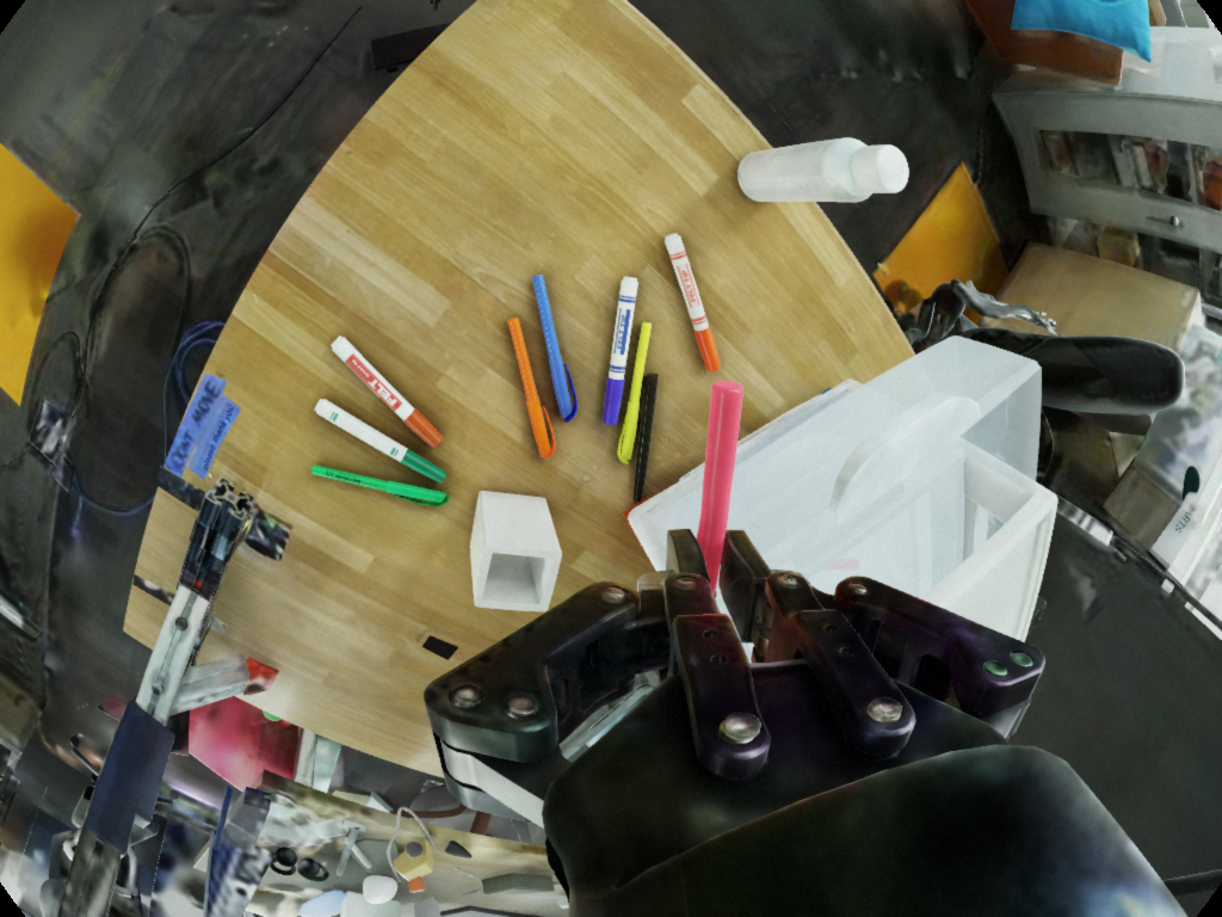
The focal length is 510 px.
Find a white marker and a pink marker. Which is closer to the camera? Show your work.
White marker: pixel (623, 325), depth ≈ 43.8 cm
Pink marker: pixel (718, 441), depth ≈ 14.2 cm
Compare the depths: 14.2 < 43.8
Answer: pink marker
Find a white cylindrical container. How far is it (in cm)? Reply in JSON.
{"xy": [760, 170], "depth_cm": 37.9}
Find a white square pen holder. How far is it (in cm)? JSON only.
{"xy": [500, 576], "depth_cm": 46.2}
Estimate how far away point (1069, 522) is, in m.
0.980
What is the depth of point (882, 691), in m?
0.074
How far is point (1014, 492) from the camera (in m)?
0.291
